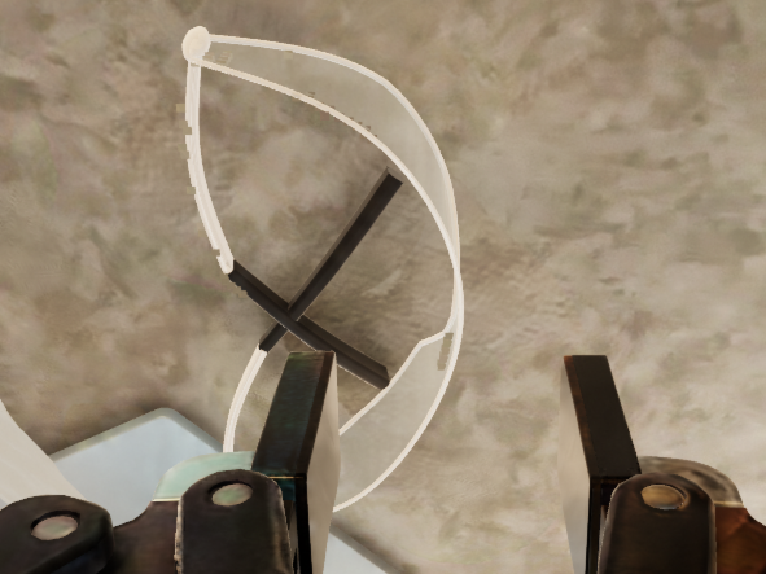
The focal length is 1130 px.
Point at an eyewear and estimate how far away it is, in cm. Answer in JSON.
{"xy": [324, 74], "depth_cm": 25.8}
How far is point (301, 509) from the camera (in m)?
0.137
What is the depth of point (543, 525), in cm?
37.2
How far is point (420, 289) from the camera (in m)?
0.316
